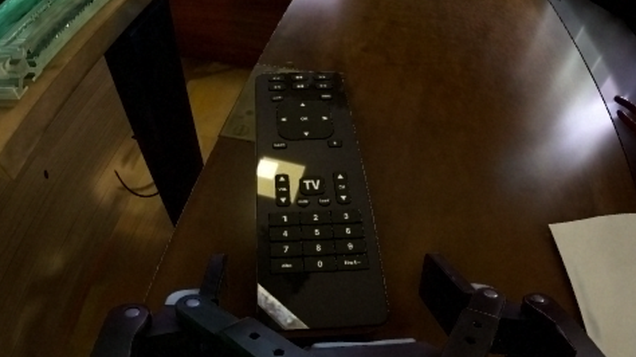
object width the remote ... 54 millimeters
